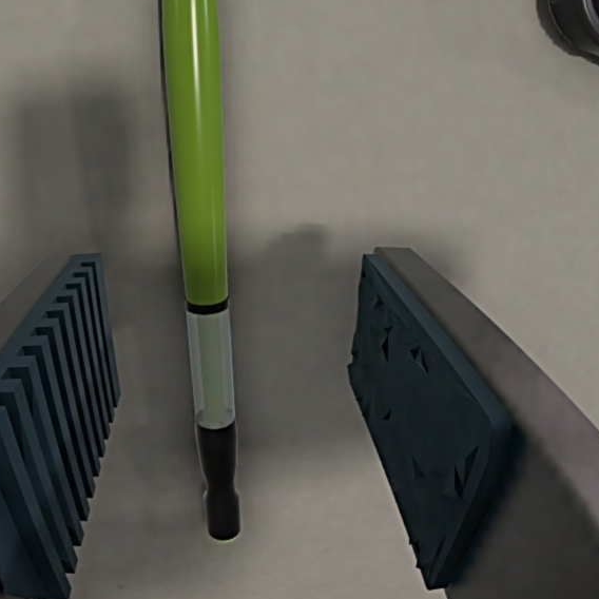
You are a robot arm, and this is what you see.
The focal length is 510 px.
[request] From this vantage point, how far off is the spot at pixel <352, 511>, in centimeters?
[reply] The spot at pixel <352, 511> sits about 13.9 centimeters away.
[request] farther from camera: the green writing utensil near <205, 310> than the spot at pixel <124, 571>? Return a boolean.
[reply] False
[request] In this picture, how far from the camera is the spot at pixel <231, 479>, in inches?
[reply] That's 4.6 inches.
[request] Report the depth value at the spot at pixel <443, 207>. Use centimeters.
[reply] Roughly 10.6 centimeters from the viewpoint.
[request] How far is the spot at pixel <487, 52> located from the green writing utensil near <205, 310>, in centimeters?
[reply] Around 7.9 centimeters, point to point.
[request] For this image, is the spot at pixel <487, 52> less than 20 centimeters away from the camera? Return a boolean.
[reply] True
